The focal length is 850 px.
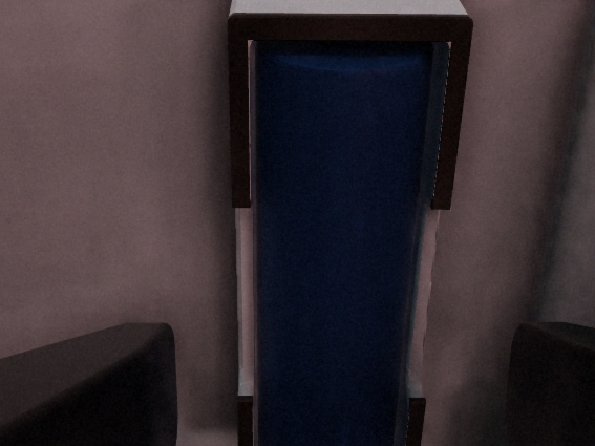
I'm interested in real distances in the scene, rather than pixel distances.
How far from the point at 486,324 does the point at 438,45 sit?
3.7 centimetres

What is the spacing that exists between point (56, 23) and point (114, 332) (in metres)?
0.031

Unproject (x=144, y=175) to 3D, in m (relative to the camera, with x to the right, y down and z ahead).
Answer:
(-0.015, -0.005, 0.085)

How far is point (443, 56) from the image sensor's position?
6.7 centimetres

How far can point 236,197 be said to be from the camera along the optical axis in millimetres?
71

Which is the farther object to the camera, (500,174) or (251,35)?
(500,174)

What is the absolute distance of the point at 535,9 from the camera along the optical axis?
0.252 feet

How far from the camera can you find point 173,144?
0.083 meters

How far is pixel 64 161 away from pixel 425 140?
0.116 ft

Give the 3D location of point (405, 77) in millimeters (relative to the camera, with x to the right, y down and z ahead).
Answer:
(8, -11, 66)

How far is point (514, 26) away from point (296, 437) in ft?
0.144

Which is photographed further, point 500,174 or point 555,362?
point 500,174

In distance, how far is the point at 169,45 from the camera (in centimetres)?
7.8

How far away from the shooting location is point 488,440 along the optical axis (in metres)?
0.104

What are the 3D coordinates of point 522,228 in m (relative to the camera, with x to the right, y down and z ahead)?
(0.023, 0.001, 0.088)

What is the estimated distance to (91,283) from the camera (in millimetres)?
91

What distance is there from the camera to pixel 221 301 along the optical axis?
9.3cm

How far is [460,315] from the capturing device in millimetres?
94
